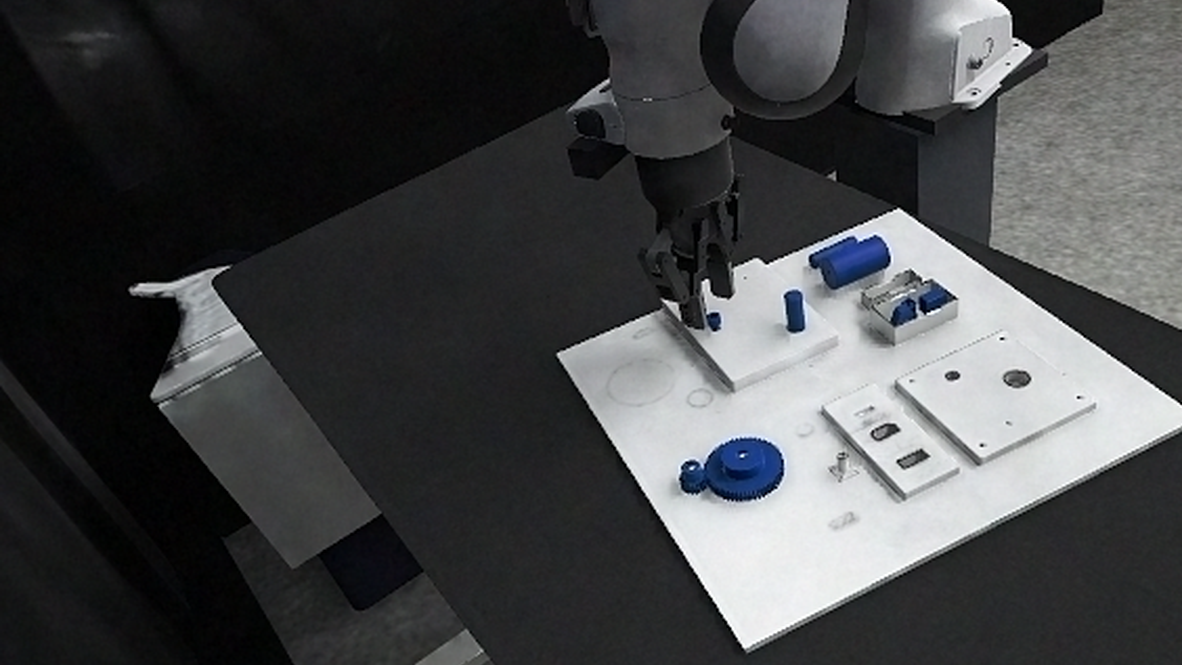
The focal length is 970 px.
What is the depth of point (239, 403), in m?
1.41
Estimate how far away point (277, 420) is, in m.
1.46
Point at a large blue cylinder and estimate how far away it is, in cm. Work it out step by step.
Pixel: (841, 269)
Endpoints: (821, 276), (888, 248)
Span in the image = √((888 − 821)² + (276 − 248)²) = 73 px
Actual span ≈ 6.6 cm
Distance from the camera = focal length × actual span ÷ span in the image = 970 × 6.6 ÷ 73 = 87.7 cm
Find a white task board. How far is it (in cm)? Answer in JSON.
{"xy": [967, 418], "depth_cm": 75.0}
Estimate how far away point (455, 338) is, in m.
0.98
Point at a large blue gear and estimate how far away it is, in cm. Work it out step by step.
Pixel: (761, 454)
Endpoints: (704, 468), (783, 468)
Span in the image = 783 − 704 = 79 px
Actual span ≈ 6.2 cm
Distance from the camera = focal length × actual span ÷ span in the image = 970 × 6.2 ÷ 79 = 76.1 cm
